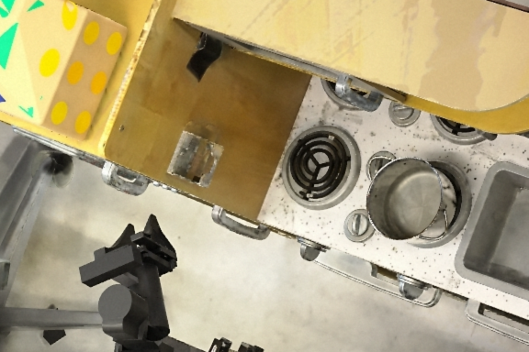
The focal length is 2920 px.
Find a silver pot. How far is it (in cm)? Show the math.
Position in the image: (420, 196)
Opposite edges: (366, 197), (456, 203)
Apparent size = √((456 − 366)² + (203 − 197)²) = 90 px
Real size ≈ 13.6 cm
Depth = focal length × real size ÷ apparent size = 2920 × 13.6 ÷ 90 = 441.2 cm
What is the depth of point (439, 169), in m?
4.432
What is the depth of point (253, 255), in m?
5.255
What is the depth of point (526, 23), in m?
3.932
